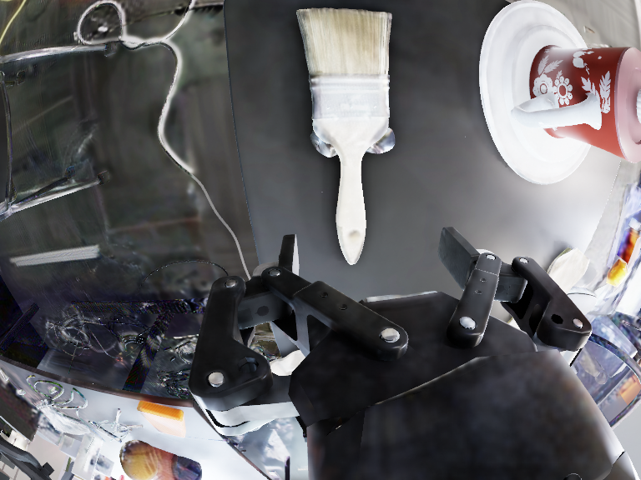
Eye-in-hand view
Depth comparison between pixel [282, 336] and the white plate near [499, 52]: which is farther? Pixel [282, 336], by depth.
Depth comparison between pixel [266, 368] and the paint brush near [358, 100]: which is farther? The paint brush near [358, 100], by depth.
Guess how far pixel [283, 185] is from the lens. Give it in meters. It's roughly 0.217m from the lens.
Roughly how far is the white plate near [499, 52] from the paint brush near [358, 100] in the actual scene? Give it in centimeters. About 14.2cm, straight-line.
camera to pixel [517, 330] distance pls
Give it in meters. 0.076m, roughly.
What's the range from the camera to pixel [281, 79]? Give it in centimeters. Depth: 17.8cm.
